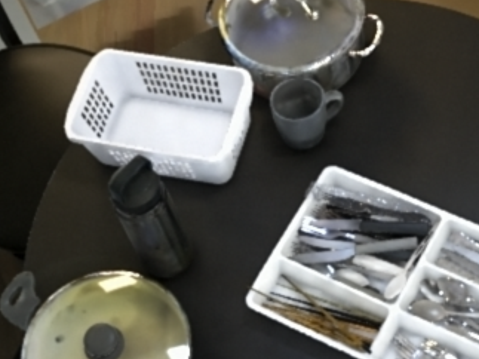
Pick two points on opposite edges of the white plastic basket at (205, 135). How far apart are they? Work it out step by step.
Real size ≈ 30.4 cm
Edges: (71, 101), (247, 128)
Size in the image = √((247 - 71)² + (128 - 101)²) = 178 px
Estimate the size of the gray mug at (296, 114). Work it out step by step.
Real size ≈ 11.1 cm
Edges: (282, 137), (317, 83)
Size in the image = √((317 - 282)² + (137 - 83)²) = 64 px
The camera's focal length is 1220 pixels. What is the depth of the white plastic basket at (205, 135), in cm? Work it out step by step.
Distance from the camera = focal length × real size / size in the image = 1220 × 30.4 / 178 = 208.4 cm
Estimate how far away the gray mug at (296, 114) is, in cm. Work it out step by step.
Distance from the camera = focal length × real size / size in the image = 1220 × 11.1 / 64 = 211.6 cm
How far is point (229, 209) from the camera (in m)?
2.090
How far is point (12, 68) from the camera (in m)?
2.644
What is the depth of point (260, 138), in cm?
214.7
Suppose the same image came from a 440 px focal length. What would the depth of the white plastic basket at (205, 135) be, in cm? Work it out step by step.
Distance from the camera = focal length × real size / size in the image = 440 × 30.4 / 178 = 75.1 cm
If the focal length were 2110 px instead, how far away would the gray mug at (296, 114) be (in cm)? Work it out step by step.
Distance from the camera = focal length × real size / size in the image = 2110 × 11.1 / 64 = 366.0 cm
